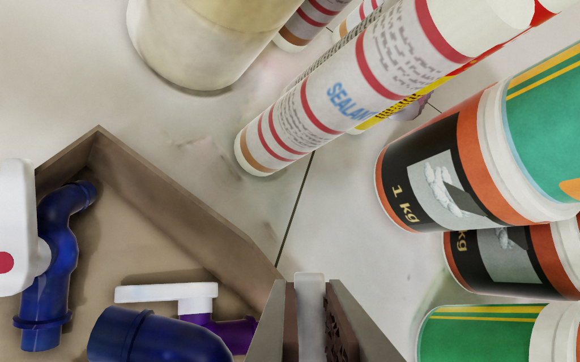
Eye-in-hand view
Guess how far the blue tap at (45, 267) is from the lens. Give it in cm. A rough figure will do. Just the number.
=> 19
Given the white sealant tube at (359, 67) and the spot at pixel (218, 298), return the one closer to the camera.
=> white sealant tube at (359, 67)
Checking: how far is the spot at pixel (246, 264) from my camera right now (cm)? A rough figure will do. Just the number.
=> 24
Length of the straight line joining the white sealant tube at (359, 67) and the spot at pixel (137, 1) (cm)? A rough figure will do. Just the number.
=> 16
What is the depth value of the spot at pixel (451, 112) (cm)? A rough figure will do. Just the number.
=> 31
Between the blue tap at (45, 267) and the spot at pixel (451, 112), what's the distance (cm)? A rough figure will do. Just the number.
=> 29
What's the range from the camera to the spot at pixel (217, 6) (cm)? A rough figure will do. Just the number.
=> 21
